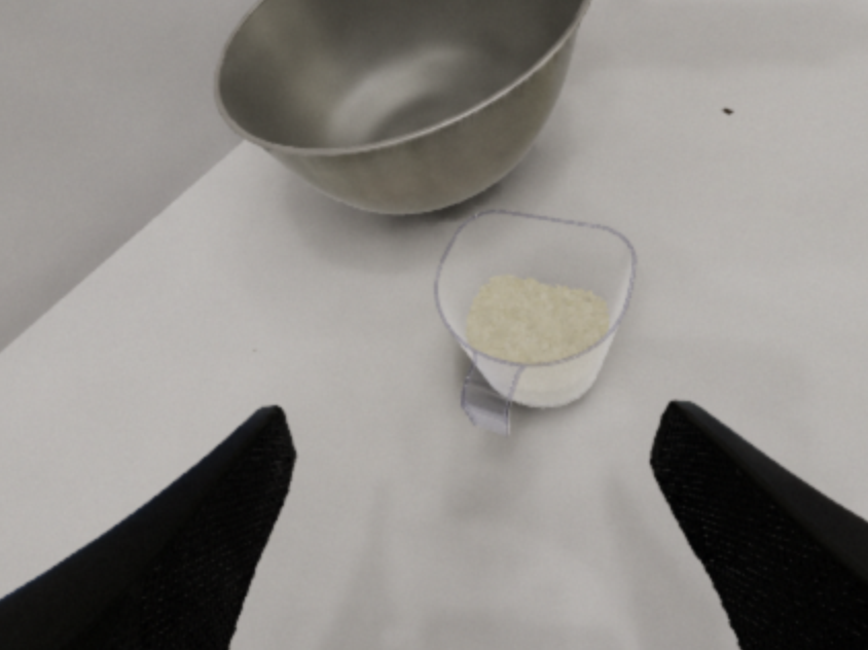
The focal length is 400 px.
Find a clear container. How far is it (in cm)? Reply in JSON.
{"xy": [552, 264], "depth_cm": 17.7}
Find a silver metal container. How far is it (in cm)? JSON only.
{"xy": [365, 89], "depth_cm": 32.4}
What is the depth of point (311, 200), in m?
0.307
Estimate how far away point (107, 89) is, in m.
0.285
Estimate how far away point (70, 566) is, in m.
0.060
